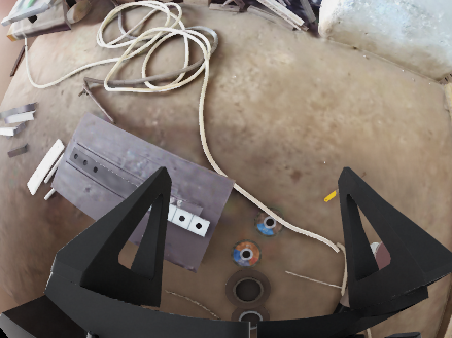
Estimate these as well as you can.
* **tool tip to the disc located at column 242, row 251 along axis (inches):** 3
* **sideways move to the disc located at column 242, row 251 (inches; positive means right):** -1
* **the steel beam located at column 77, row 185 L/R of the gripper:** left
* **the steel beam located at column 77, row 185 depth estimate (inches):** 14
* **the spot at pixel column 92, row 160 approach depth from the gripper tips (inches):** 6
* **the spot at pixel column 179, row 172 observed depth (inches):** 15
